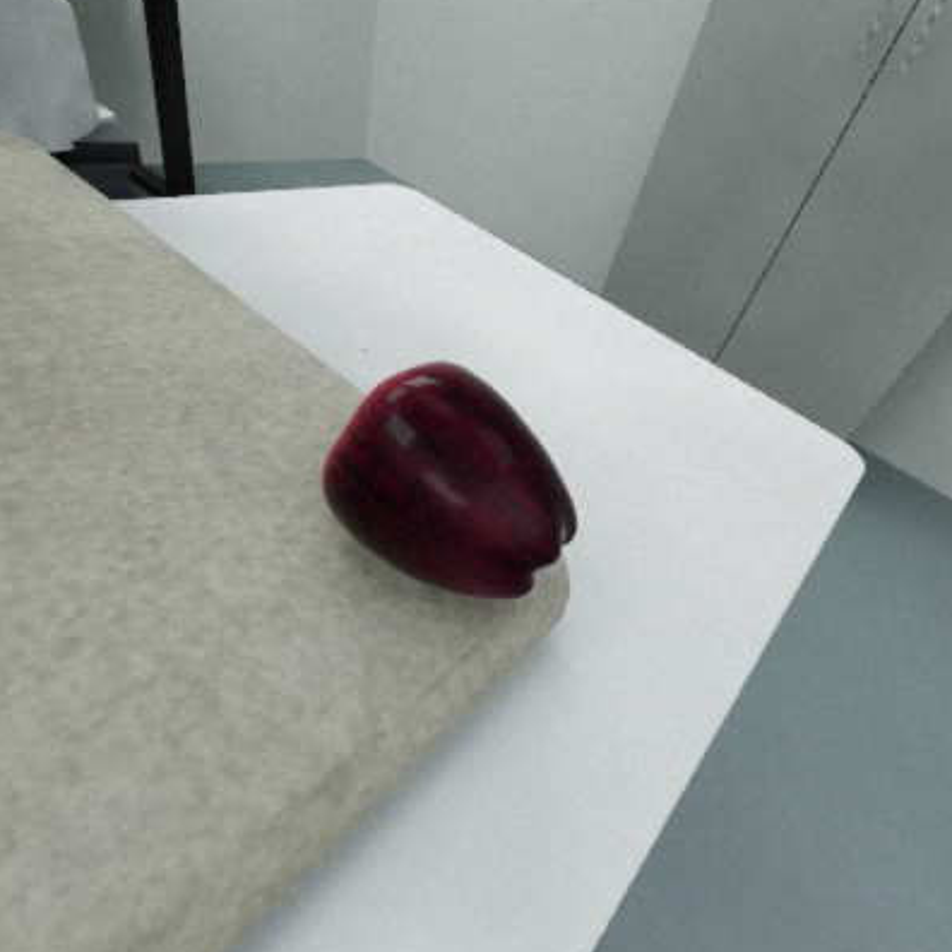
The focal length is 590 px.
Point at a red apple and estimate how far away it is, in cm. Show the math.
Position in the image: (417, 486)
Edges: (353, 411), (555, 562)
Apparent size = √((555 - 353)² + (562 - 411)²) = 252 px
Physical size ≈ 7.3 cm
Distance from the camera = focal length × physical size / apparent size = 590 × 7.3 / 252 = 17.1 cm
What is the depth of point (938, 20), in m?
1.251
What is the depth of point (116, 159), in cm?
49.3
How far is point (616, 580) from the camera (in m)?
0.303
